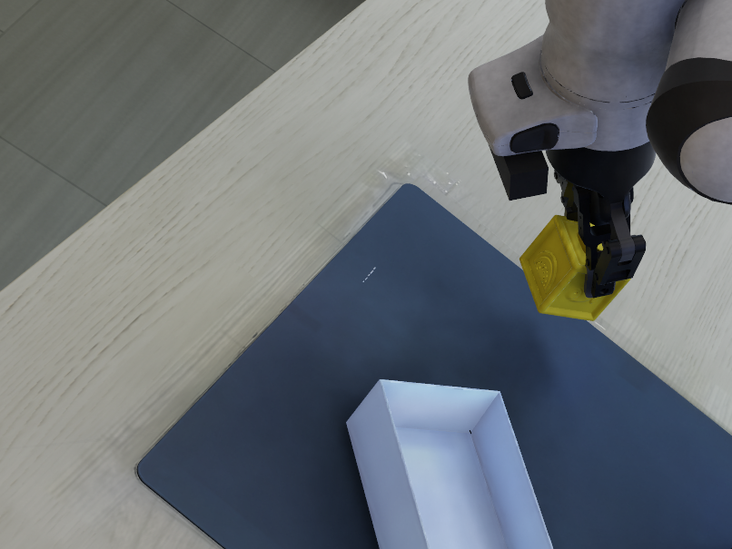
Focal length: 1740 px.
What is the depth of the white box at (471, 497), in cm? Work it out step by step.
Physical size ~ 10.7 cm
Opposite edges: (373, 524), (531, 482)
Size in the image = sqrt((531 - 373)**2 + (524 - 482)**2) = 163 px
Distance from the camera = focal length * physical size / size in the image = 1740 * 10.7 / 163 = 114.2 cm
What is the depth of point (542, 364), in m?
1.284
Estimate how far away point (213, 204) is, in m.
1.222
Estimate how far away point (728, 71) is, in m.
0.957
